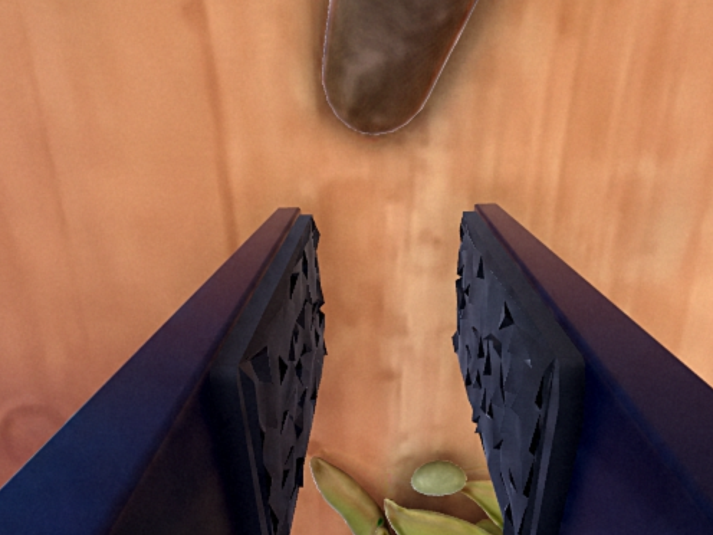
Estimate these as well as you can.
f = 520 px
What is the distance between the camera and the spot at 130,23? Spell it out. four inches
What's the length of the vector from the spot at 397,424 to the spot at 95,203? Spell it out. three inches
Let me know the depth of the spot at 380,219. Spell it out. five inches
Compute the depth of the spot at 191,104 in camera coordinates. Spell it out. four inches
The spot at 397,424 or the spot at 518,240, which one's closer? the spot at 518,240
What's the camera depth reading for the spot at 95,203? Spell it out. five inches
In this image, is the spot at 55,151 over 10 inches away from the camera? no
